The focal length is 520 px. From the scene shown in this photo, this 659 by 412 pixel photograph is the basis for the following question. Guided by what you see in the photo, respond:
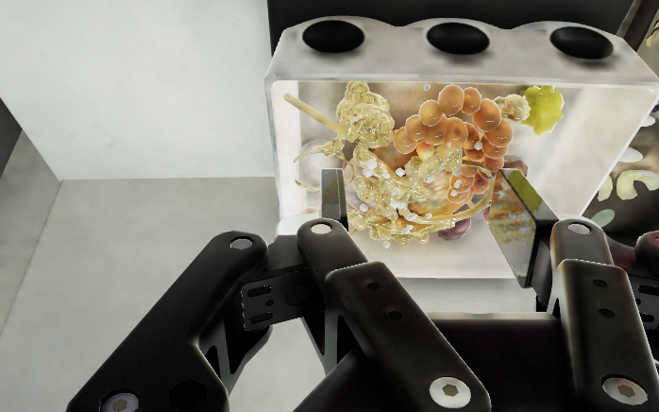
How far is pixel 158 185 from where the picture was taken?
27.2cm

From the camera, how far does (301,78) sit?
0.137m

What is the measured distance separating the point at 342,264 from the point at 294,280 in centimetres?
1.5

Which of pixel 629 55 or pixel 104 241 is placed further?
pixel 104 241

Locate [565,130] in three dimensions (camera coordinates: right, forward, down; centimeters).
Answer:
(8.3, 18.2, -2.6)

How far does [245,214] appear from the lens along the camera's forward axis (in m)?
0.259

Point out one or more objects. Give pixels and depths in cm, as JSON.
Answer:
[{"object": "cream curved trinket", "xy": [623, 192], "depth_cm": 21.3}]

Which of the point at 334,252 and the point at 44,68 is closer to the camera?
the point at 334,252

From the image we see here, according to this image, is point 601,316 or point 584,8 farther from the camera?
point 584,8

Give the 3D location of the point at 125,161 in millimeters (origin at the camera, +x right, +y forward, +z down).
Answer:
(-104, 264, -23)

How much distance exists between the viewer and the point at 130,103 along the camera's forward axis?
0.233m

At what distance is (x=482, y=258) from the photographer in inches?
8.76

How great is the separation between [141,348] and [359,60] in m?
0.091

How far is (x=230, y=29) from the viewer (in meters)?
0.202

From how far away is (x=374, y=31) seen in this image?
0.488 feet

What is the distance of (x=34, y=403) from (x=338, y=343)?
16.4cm

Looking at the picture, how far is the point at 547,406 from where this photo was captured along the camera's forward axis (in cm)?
8.0

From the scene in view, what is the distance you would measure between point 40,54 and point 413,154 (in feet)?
0.512
